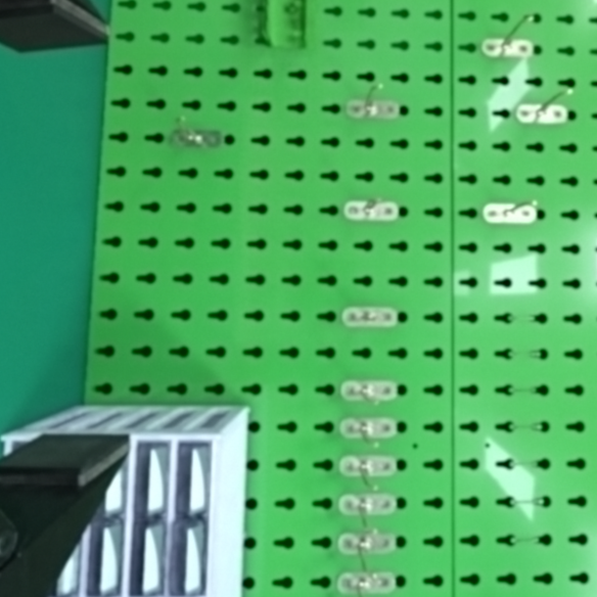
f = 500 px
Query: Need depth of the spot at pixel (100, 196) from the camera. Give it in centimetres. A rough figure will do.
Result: roughly 75 centimetres
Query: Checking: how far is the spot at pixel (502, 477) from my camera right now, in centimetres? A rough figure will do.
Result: roughly 68 centimetres
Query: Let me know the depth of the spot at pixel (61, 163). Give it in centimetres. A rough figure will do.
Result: roughly 67 centimetres
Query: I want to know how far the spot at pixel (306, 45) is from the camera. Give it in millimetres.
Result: roughly 708 millimetres
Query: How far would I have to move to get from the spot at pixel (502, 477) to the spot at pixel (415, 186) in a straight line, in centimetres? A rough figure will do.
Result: roughly 42 centimetres
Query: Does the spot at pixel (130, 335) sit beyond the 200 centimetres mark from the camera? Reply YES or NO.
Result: NO
